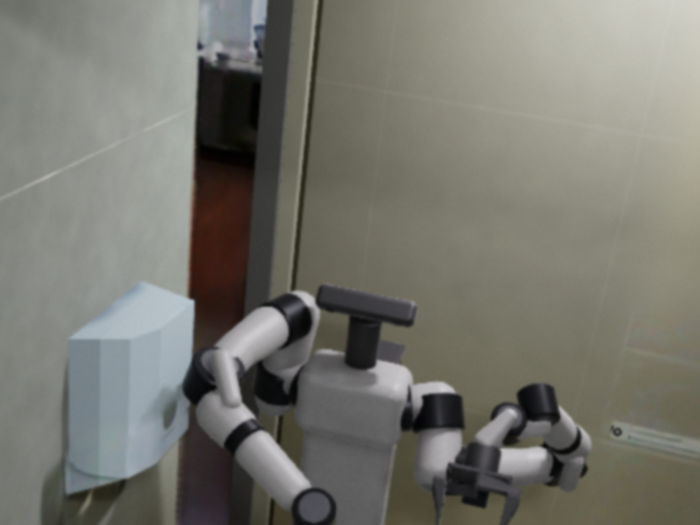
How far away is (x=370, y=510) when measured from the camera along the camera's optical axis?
175.2 centimetres

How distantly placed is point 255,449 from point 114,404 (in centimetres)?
23.4

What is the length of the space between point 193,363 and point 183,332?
0.080 m

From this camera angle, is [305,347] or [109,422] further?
[305,347]

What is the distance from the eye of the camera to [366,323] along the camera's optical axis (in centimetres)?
164.1

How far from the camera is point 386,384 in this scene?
5.371ft

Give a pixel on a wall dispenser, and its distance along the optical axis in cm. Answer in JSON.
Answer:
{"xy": [87, 472], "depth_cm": 146.6}

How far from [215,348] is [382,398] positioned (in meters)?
0.316

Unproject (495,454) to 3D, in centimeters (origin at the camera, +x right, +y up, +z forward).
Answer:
(23.1, -30.4, 146.2)

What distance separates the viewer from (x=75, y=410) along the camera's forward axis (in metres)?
1.419

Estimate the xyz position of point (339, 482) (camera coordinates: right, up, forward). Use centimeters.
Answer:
(-1.9, -41.5, 174.7)

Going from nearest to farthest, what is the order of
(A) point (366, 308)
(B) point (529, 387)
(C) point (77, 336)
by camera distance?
(C) point (77, 336) → (B) point (529, 387) → (A) point (366, 308)

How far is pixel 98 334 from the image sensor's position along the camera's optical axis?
4.577 ft

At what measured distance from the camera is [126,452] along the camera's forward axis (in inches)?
57.70

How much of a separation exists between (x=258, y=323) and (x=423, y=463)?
15.00 inches

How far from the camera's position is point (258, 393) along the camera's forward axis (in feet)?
5.704

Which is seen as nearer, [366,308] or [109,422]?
[109,422]

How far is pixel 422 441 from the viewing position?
1.651 meters
